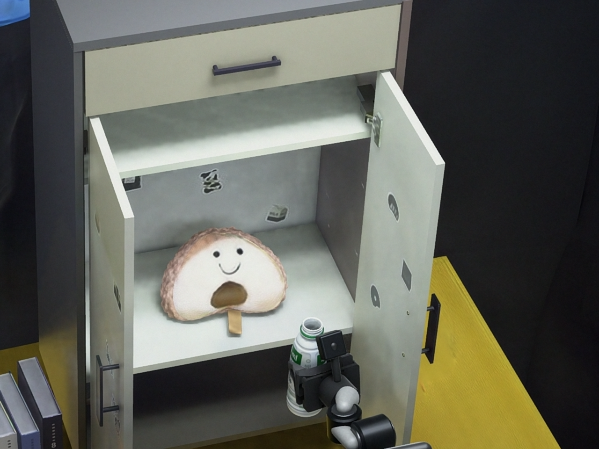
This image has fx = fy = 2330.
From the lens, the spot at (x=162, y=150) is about 376 cm away.
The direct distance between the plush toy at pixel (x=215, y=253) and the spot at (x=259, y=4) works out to 61 cm.
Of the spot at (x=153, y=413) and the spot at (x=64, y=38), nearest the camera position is the spot at (x=64, y=38).
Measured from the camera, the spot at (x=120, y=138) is 378 cm away.
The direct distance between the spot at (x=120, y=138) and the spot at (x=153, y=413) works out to 64 cm.
